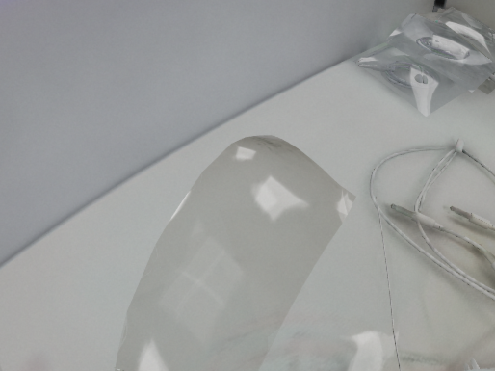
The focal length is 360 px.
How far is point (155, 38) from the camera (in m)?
0.176
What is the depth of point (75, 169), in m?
0.185
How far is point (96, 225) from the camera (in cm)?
19.4
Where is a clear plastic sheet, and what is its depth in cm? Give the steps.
Location: (263, 212)
Edge pixels: (157, 241), (287, 313)
Size in the image = √((287 − 157)² + (313 − 241)²) = 149 px
Actual size ≈ 6.3 cm
Distance from the camera = focal length × actual size / size in the image = 360 × 6.3 / 149 = 15.2 cm
